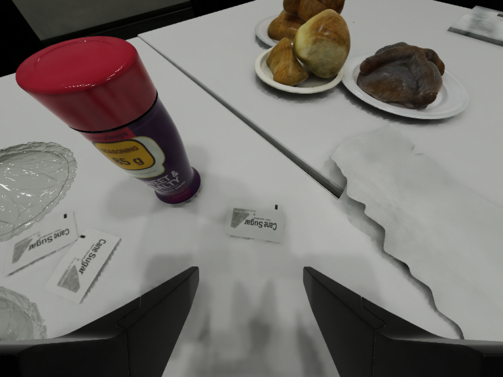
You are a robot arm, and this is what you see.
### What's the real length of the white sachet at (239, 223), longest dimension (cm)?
5.6 cm.

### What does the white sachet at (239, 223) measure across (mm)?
37 mm.

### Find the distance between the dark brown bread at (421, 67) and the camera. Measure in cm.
22.3 cm.

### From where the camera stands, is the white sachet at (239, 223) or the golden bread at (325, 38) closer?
The white sachet.

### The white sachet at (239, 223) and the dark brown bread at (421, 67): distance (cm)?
32.5 cm.

